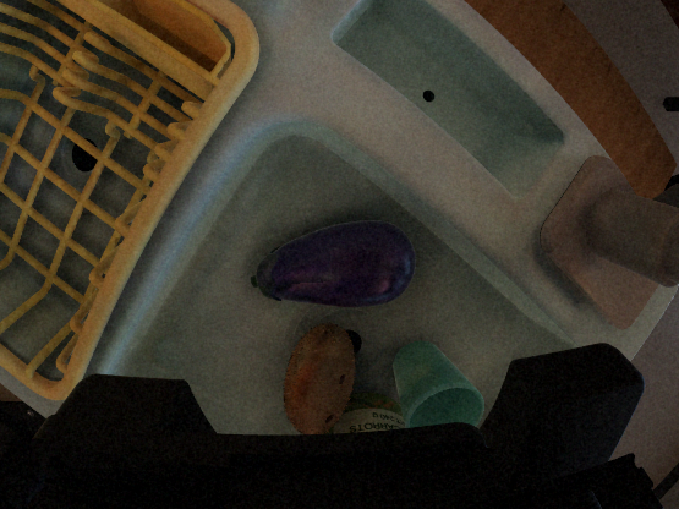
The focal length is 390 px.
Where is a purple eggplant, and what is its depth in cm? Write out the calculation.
Pixel: (356, 271)
Edge pixels: (258, 263), (415, 263)
Size in the image = 415 - 258 = 157 px
True size ≈ 7.1 cm
Distance = focal length * true size / size in the image = 390 * 7.1 / 157 = 17.6 cm
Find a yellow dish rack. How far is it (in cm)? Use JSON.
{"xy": [125, 3], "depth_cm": 11.9}
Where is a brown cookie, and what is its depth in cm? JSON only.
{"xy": [312, 382], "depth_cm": 16.8}
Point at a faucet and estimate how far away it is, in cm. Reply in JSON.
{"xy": [628, 295], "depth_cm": 15.0}
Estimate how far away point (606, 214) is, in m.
0.126
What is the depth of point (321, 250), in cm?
16.4
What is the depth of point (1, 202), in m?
0.167
